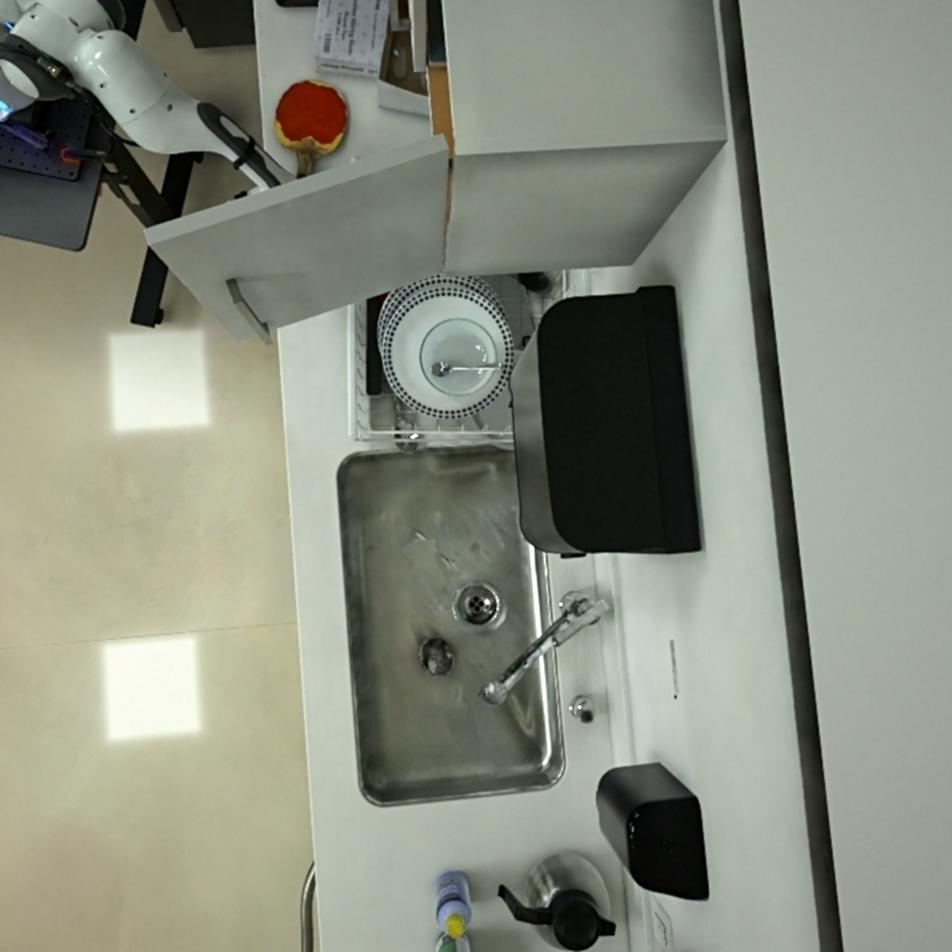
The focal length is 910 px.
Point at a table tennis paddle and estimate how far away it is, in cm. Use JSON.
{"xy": [315, 133], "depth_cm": 192.4}
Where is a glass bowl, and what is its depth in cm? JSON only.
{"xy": [446, 340], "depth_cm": 182.5}
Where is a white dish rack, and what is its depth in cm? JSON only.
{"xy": [489, 423], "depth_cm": 190.7}
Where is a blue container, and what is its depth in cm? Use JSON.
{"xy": [454, 898], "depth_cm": 169.6}
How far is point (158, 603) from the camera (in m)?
2.679
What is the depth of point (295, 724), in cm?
267.7
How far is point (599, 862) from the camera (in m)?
1.859
